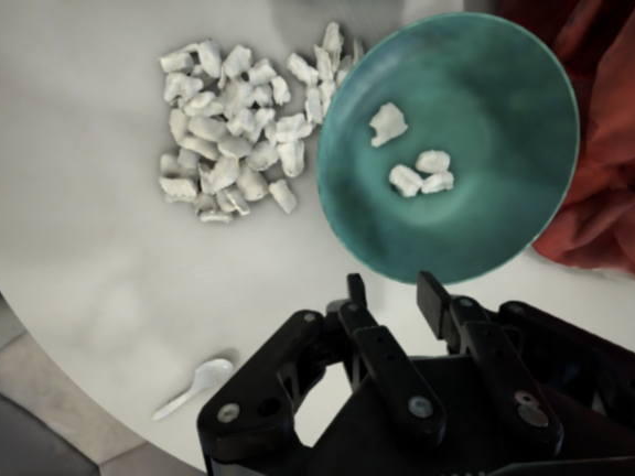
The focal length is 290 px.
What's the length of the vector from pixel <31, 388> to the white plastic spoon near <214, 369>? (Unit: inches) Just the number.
29.2
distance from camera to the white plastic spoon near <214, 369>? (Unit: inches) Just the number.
13.4
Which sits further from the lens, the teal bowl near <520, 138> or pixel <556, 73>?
teal bowl near <520, 138>
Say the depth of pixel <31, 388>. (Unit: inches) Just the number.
30.6
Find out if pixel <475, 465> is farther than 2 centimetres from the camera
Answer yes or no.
Yes.
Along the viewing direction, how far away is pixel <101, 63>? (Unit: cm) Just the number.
24.1
